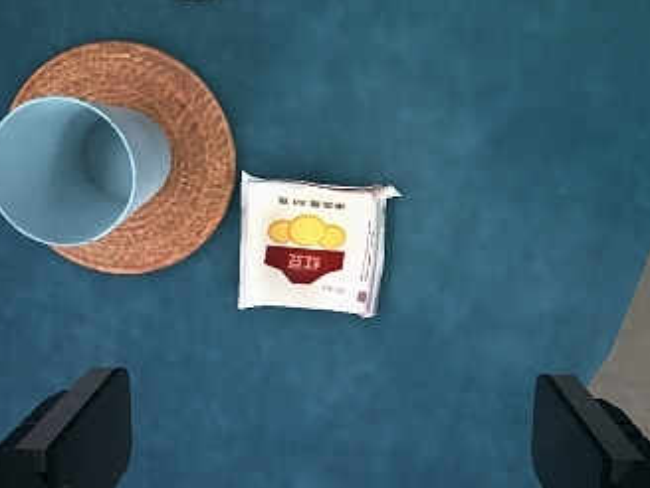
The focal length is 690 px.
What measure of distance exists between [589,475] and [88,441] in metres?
0.086

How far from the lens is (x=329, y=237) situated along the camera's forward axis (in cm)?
43.9

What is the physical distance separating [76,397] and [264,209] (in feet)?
1.031

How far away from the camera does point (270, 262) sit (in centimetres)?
44.6

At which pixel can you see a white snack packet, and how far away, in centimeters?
[337, 239], 43.9 centimeters

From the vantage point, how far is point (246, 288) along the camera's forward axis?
453mm

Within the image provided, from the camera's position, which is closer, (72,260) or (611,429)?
(611,429)

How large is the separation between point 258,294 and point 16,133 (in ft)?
0.570

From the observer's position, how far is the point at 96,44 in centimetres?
44.4

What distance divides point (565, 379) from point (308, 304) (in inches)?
12.72

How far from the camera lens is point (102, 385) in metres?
0.134

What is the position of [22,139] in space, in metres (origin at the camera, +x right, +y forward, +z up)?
(-0.168, 0.384, 0.058)

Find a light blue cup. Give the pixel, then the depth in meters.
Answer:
(74,155), 0.447 meters

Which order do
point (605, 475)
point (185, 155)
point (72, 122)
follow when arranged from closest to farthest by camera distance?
point (605, 475) → point (72, 122) → point (185, 155)

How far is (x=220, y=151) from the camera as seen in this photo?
0.455 metres

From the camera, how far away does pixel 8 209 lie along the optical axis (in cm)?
37.0

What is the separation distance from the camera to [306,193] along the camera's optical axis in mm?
436

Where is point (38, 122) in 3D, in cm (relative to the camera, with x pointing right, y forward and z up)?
(-16.1, 38.6, 6.9)

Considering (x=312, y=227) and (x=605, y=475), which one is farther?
(x=312, y=227)
